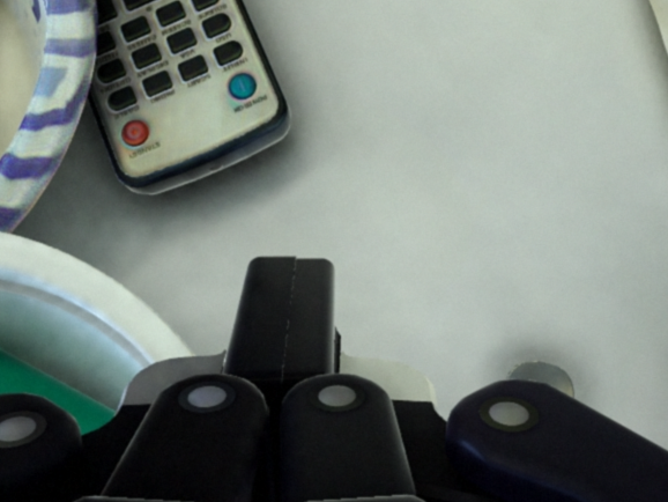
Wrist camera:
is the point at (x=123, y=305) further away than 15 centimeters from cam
Yes.
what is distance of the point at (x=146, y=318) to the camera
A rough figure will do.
20 centimeters.
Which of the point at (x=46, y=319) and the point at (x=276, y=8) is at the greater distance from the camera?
The point at (x=276, y=8).
